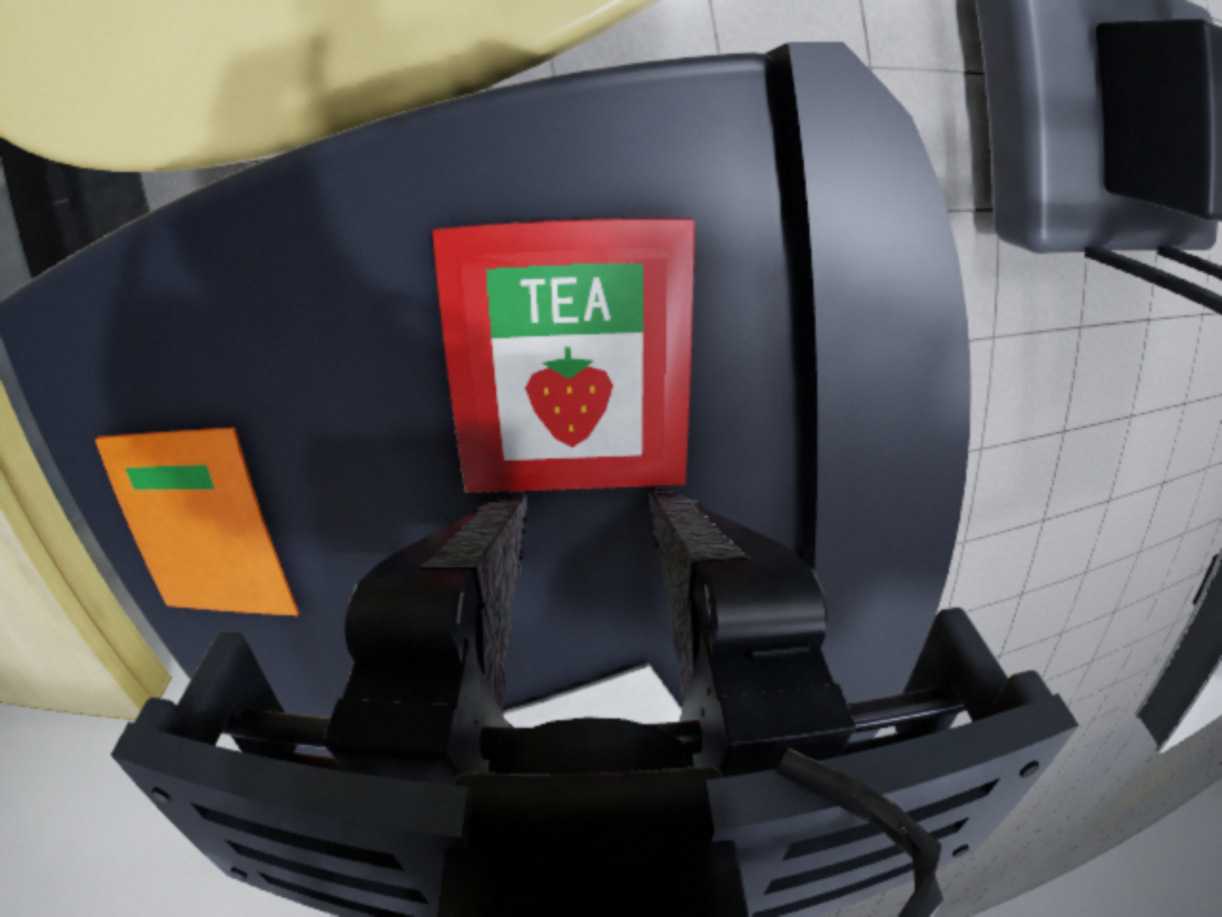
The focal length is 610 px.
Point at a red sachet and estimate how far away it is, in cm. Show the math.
Position in the image: (610, 392)
Edges: (446, 359), (691, 350)
Apparent span = √((691 - 446)² + (359 - 350)²) = 245 px
True span ≈ 6.3 cm
Depth = focal length · true span / apparent span = 610 · 6.3 / 245 = 15.7 cm
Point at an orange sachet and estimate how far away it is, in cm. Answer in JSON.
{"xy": [212, 516], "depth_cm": 17.0}
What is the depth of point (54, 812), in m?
0.471
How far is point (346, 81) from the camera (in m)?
0.317
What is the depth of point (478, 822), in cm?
6.2
